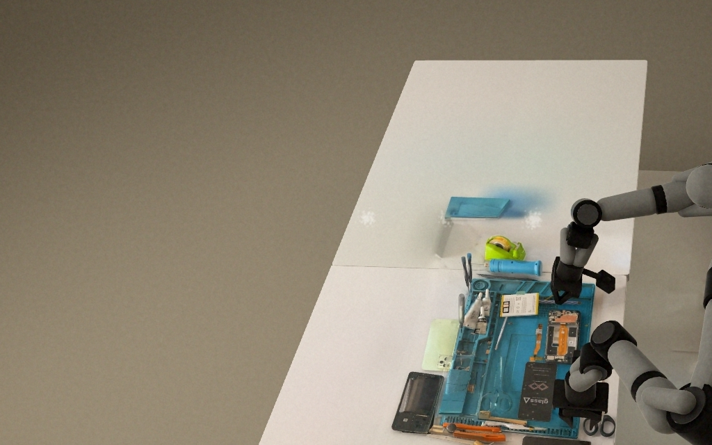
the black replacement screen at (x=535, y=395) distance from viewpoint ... 2.18 m
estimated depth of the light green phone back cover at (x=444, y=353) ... 2.32 m
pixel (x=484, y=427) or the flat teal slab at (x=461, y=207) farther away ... the flat teal slab at (x=461, y=207)
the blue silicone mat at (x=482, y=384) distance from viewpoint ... 2.23 m
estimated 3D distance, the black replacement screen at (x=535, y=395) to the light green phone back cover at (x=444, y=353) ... 0.25 m
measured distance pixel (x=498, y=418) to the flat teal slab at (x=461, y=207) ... 0.72 m
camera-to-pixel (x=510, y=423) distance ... 2.13 m
